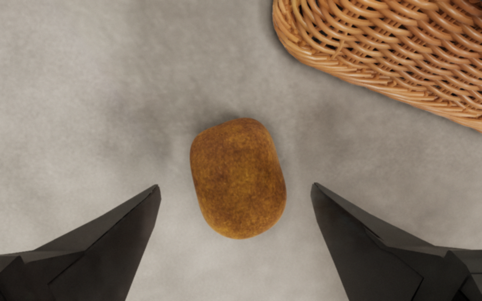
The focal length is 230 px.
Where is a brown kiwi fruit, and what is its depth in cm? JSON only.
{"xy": [230, 171], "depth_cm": 11.8}
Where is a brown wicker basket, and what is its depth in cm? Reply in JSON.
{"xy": [286, 19], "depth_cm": 14.5}
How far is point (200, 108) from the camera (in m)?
0.160
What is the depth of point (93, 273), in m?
0.076
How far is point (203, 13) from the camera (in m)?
0.153
